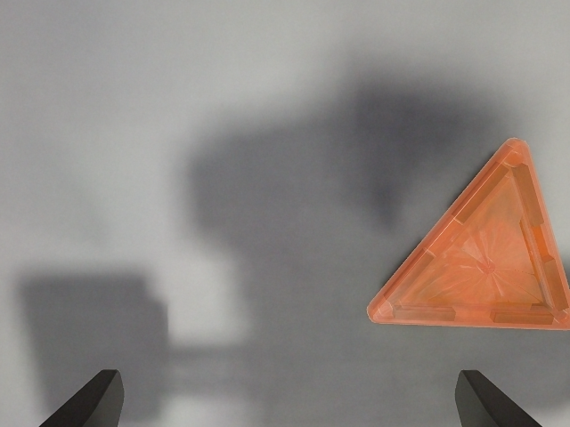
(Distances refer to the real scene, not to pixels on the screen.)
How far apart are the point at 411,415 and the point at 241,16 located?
151 mm

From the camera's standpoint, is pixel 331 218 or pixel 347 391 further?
pixel 347 391

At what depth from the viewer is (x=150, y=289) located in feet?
0.48

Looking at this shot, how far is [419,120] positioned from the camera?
5.11 inches

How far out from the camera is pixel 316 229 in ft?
0.46

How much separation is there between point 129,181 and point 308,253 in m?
0.06

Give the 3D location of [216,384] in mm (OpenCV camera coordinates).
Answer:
(-24, 62, 160)

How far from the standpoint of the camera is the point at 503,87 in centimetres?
12.8

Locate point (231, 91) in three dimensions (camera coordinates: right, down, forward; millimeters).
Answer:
(-15, -34, 125)

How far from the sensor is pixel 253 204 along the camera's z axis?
13.6cm

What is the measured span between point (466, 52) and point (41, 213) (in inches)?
5.22

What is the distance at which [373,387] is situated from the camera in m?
0.16

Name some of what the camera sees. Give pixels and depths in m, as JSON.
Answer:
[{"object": "orange triangle tile", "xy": [491, 245], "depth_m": 0.139}]

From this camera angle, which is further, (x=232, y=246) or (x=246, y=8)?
(x=232, y=246)

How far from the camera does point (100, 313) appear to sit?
0.15 metres

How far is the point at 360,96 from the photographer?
12.7 cm

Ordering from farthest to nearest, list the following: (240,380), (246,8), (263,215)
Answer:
(240,380) → (263,215) → (246,8)
